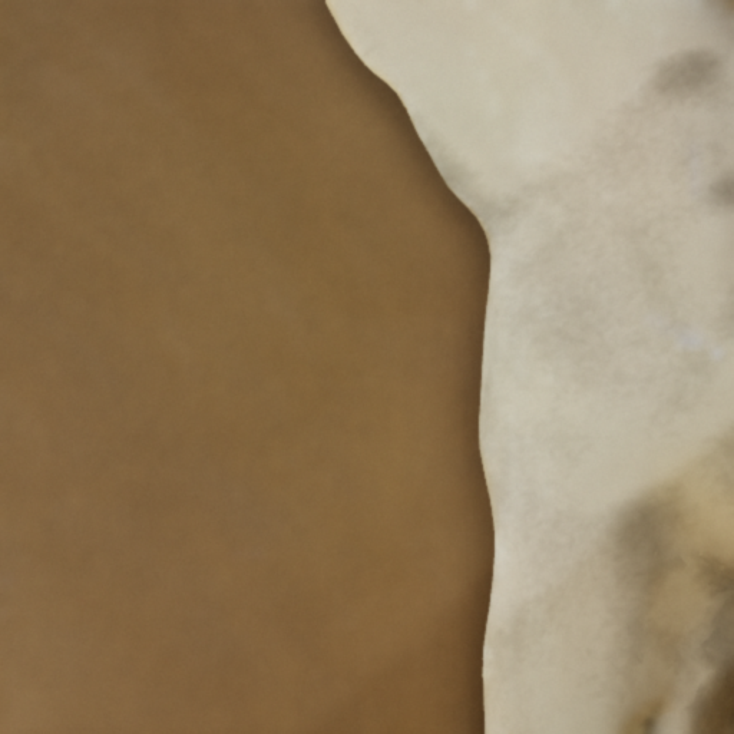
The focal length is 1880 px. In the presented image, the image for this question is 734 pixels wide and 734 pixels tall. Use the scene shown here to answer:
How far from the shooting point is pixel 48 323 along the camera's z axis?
54.3 cm

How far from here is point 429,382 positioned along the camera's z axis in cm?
51.5

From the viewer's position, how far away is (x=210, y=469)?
1.715ft

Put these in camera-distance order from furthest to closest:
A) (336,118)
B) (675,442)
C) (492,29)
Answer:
(336,118) → (492,29) → (675,442)

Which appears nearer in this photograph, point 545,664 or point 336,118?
point 545,664

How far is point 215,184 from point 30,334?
0.226 ft

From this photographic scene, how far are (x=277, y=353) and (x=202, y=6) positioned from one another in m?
0.11

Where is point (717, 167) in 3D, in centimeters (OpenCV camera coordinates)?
(8.8, -5.0, 47.4)

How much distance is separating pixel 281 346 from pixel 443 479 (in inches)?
2.35

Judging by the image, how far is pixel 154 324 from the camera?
535mm

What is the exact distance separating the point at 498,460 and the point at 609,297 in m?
0.05

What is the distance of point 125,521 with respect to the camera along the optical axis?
52.6cm

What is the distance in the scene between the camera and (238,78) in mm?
546

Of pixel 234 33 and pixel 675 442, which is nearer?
pixel 675 442

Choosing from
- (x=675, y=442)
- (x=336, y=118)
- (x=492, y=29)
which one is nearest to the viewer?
(x=675, y=442)

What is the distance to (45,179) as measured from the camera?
21.68 inches

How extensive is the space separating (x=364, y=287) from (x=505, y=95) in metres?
0.07

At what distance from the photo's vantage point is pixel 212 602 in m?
0.52

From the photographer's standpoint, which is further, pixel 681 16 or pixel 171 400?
pixel 171 400

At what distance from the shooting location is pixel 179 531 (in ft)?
1.71

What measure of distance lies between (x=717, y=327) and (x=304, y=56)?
15.4 cm

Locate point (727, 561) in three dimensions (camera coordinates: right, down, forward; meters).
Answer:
(0.092, 0.049, 0.478)

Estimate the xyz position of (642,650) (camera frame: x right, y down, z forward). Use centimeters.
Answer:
(6.8, 7.0, 46.7)
